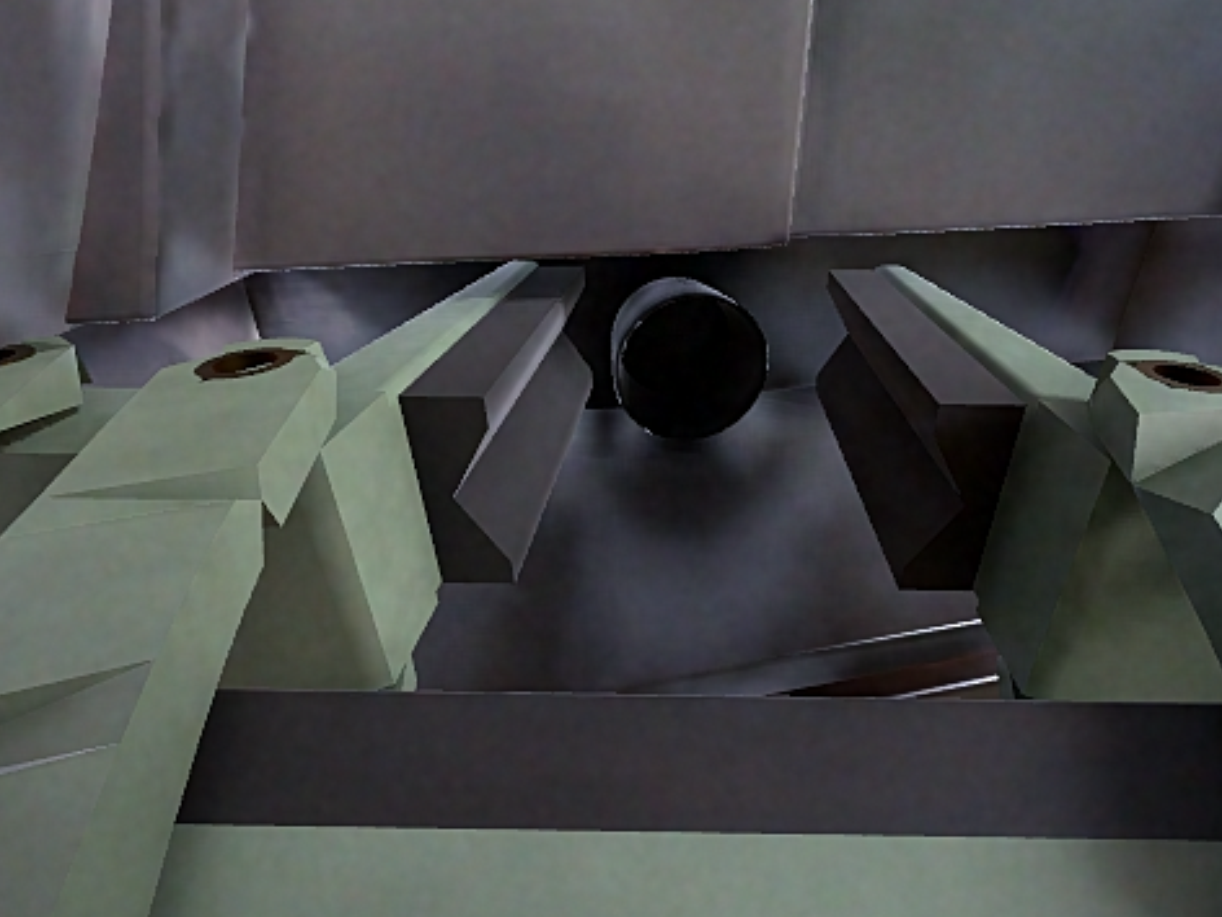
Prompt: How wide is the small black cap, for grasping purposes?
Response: 2.9 cm

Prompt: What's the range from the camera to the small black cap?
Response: 12.4 cm

